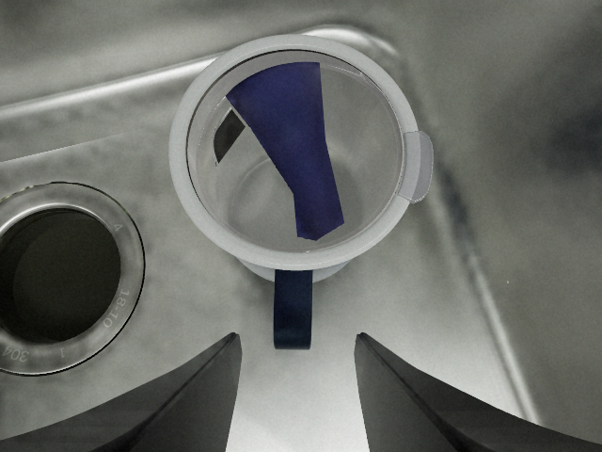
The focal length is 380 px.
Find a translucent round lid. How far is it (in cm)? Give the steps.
Position in the image: (293, 122)
Endpoints: (207, 65), (381, 240)
Apparent span = √((381 - 207)² + (240 - 65)²) = 247 px
Physical span ≈ 9.0 cm
Depth = focal length × physical span / apparent span = 380 × 9.0 / 247 = 13.8 cm
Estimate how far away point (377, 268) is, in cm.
23.4
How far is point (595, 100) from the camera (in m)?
0.14
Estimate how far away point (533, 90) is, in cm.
16.6
